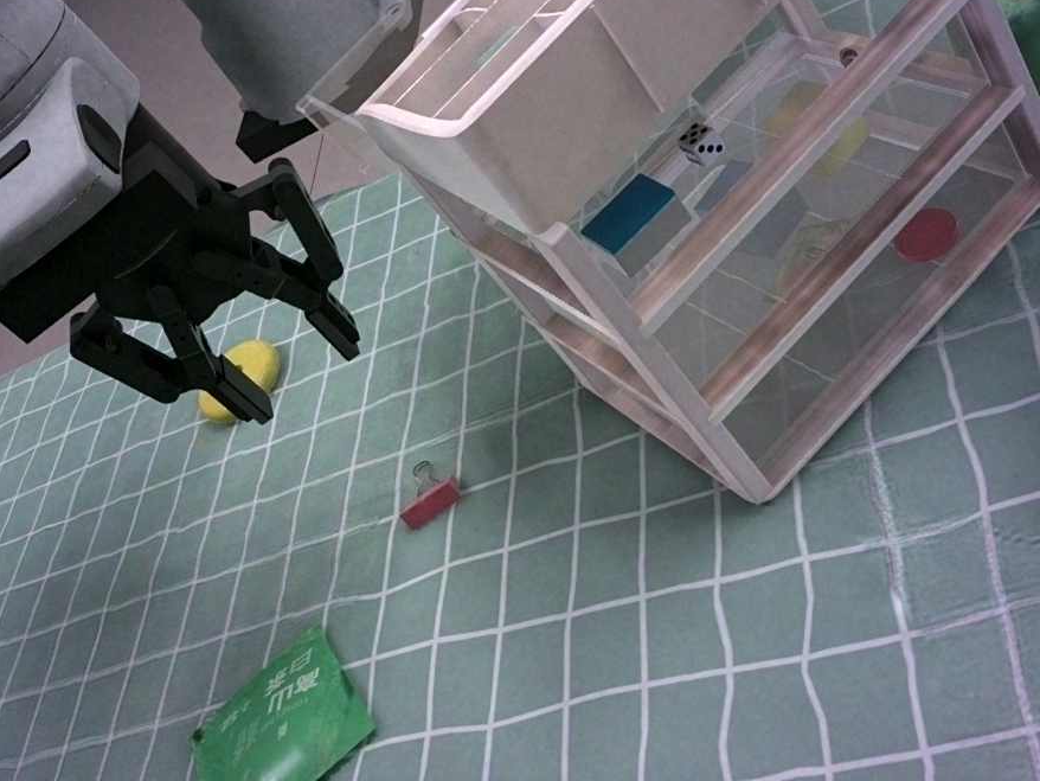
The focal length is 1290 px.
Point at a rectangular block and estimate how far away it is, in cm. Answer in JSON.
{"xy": [655, 221], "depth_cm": 62.1}
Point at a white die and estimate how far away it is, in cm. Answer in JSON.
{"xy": [704, 152], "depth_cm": 64.3}
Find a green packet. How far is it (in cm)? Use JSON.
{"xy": [321, 703], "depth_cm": 66.4}
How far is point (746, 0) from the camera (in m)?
0.491
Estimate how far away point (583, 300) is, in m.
0.514
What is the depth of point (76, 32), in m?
0.523
